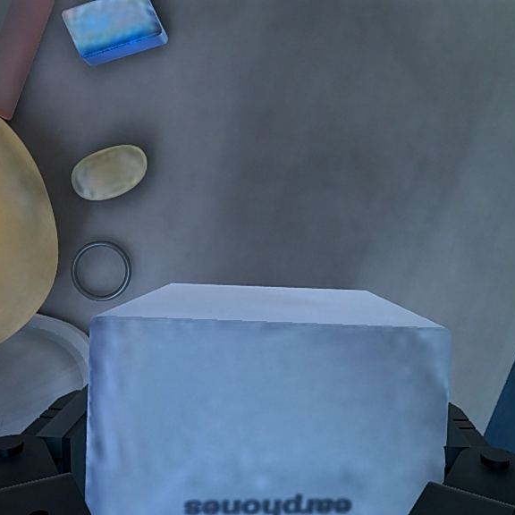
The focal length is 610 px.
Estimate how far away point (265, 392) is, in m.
0.111
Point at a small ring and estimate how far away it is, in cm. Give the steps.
Location: (95, 298)
Edge pixels: (70, 270), (131, 270)
Size in pixels = 131 - 70 = 61 px
Physical size ~ 2.5 cm
Distance = focal length * physical size / size in pixels = 610 * 2.5 / 61 = 25.0 cm
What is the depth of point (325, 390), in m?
0.112
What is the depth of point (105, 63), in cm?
25.4
